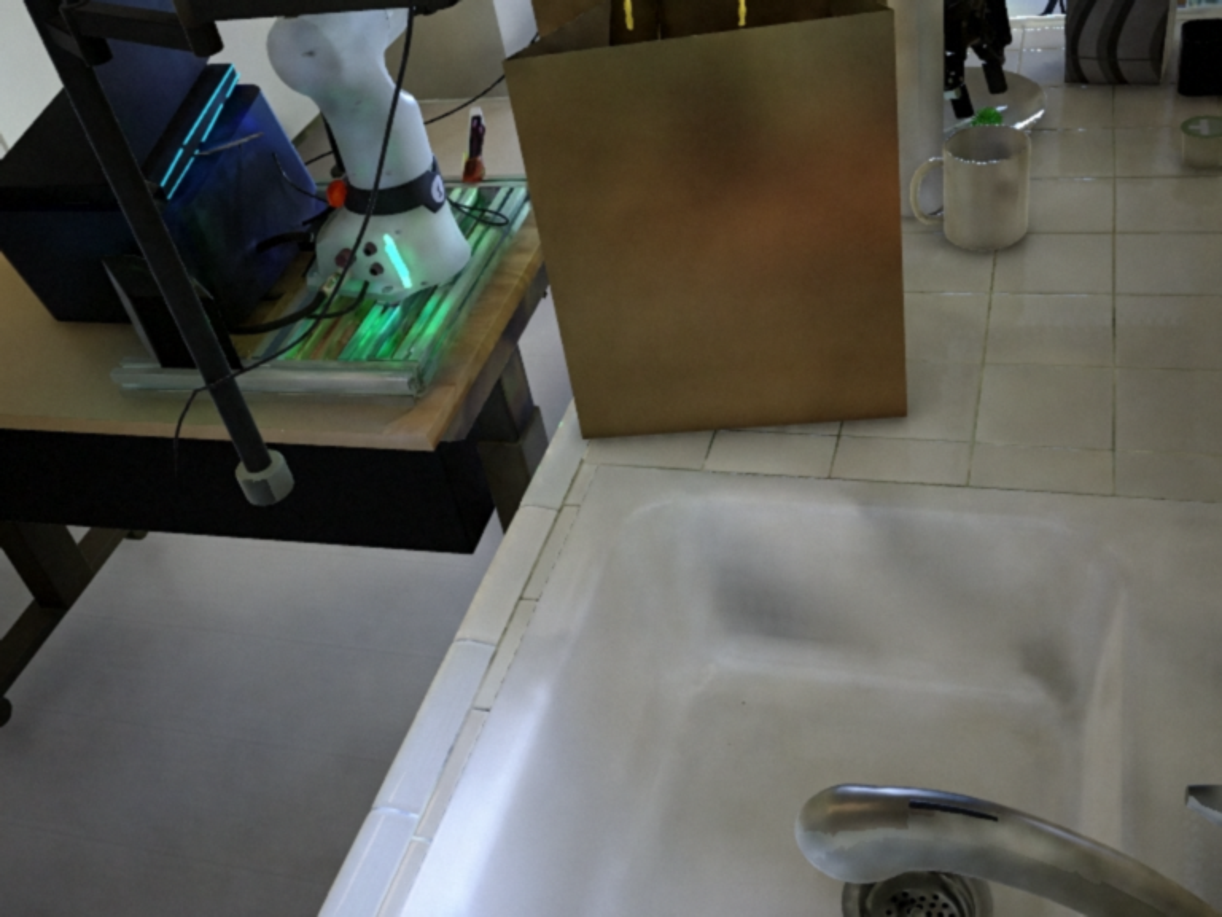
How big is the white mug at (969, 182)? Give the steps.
Actual size ≈ 12.3 cm
Edges: (967, 248), (972, 126)
Size in pixels = √((972 - 967)² + (248 - 126)²) = 122 px
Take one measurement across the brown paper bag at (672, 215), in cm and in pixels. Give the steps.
Actual size ≈ 28.5 cm
Edges: (536, 220), (900, 208)
Size in pixels = √((900 - 536)² + (220 - 208)²) = 364 px
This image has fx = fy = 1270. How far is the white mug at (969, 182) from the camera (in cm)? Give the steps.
Distance from the camera = focal length × actual size / size in pixels = 1270 × 12.3 / 122 = 128.0 cm
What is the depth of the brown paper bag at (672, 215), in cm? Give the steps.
Distance from the camera = focal length × actual size / size in pixels = 1270 × 28.5 / 364 = 99.4 cm
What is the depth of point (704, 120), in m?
0.939
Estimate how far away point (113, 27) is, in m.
1.005
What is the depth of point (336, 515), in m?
1.890
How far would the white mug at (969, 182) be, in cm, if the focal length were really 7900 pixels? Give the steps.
Distance from the camera = focal length × actual size / size in pixels = 7900 × 12.3 / 122 = 796.5 cm
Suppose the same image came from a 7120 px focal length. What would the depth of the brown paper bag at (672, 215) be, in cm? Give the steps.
Distance from the camera = focal length × actual size / size in pixels = 7120 × 28.5 / 364 = 557.5 cm
